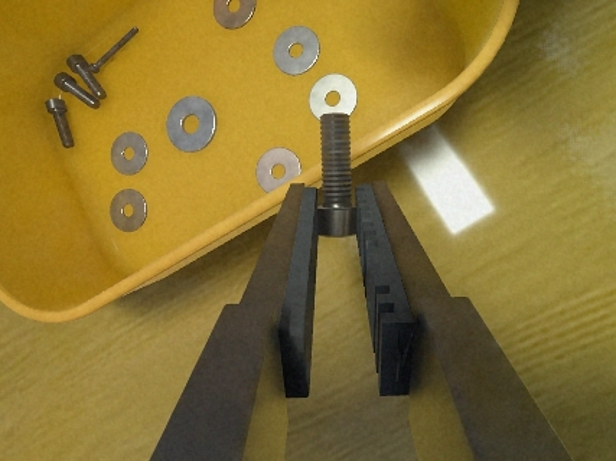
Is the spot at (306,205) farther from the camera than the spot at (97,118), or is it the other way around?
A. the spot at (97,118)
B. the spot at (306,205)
A. the spot at (97,118)
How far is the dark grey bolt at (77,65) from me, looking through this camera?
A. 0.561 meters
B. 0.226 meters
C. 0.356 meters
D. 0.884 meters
B. 0.226 meters
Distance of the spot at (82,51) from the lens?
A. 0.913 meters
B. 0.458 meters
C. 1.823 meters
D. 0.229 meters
D. 0.229 meters
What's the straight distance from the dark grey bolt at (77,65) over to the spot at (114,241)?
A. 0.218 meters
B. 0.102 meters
B. 0.102 meters
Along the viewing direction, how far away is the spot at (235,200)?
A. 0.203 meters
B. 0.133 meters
A. 0.203 meters
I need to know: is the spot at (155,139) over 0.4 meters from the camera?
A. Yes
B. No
B. No
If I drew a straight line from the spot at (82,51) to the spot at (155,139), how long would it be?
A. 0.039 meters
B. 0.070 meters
B. 0.070 meters
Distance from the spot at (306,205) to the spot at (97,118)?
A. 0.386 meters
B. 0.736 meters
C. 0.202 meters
C. 0.202 meters
